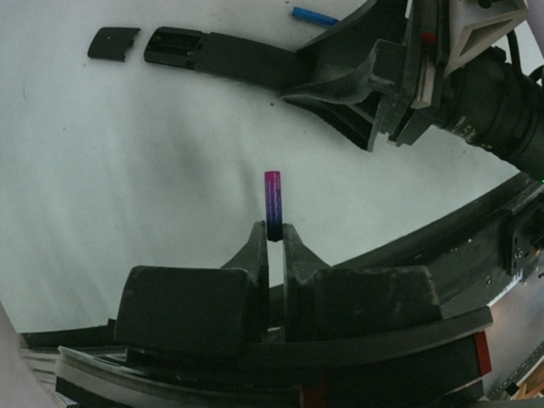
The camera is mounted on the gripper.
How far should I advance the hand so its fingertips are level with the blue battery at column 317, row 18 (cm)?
15.3 centimeters
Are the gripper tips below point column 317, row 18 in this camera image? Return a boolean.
true
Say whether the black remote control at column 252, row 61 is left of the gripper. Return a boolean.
true
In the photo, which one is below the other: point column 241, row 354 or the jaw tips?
point column 241, row 354
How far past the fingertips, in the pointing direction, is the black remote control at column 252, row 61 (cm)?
11.0 centimeters
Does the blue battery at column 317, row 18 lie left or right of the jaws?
right
